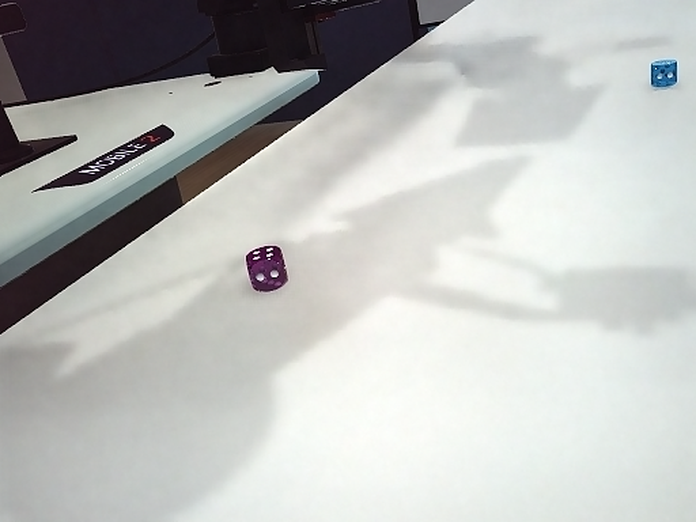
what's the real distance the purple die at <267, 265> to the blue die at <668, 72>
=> Around 255 mm
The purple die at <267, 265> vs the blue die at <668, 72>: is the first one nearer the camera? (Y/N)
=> Y
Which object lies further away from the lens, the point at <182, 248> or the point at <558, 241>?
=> The point at <182, 248>
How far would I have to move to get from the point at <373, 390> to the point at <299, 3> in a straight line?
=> Around 124 mm
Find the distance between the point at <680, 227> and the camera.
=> Around 208 mm
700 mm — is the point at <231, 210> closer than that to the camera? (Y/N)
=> Y
